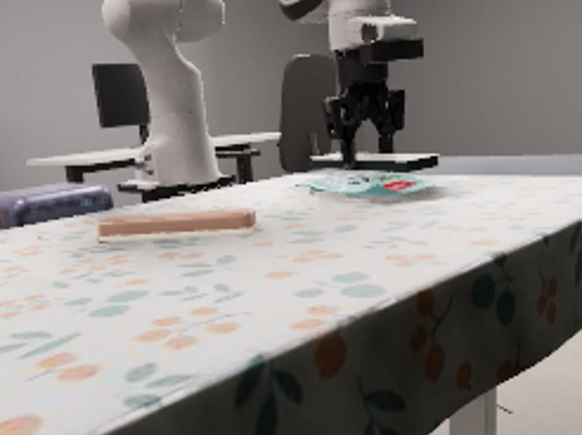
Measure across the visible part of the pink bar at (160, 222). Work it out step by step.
Actual span ≈ 19.2 cm
Edge pixels: (97, 227), (255, 217)
Span in the image = sqrt((255 - 97)^2 + (227 - 217)^2) = 158 px
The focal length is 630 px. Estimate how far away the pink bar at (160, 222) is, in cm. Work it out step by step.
Depth = focal length * actual span / span in the image = 630 * 19.2 / 158 = 76.6 cm
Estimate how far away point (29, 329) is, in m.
0.443
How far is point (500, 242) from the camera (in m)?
0.559
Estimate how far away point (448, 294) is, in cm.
47.2
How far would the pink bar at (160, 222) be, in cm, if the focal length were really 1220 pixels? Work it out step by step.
Depth = focal length * actual span / span in the image = 1220 * 19.2 / 158 = 148.3 cm
